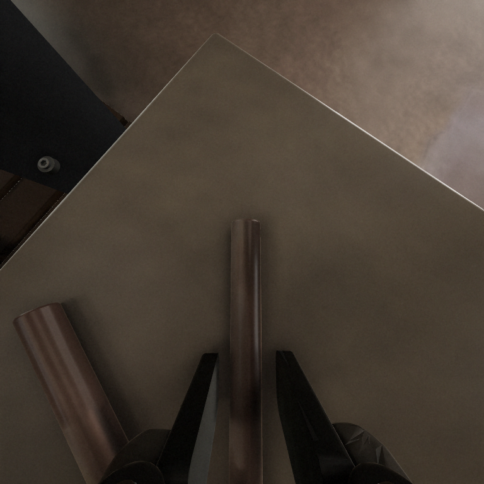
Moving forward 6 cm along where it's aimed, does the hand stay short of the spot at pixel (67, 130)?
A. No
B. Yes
B. Yes

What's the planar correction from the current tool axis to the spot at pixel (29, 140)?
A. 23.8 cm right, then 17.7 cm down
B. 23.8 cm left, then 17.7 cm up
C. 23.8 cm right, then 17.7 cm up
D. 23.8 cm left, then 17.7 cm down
B. 23.8 cm left, then 17.7 cm up

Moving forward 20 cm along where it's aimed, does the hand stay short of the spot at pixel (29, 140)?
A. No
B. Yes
A. No

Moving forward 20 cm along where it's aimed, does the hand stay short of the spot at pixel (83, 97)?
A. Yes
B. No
B. No

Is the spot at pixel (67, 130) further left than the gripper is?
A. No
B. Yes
B. Yes

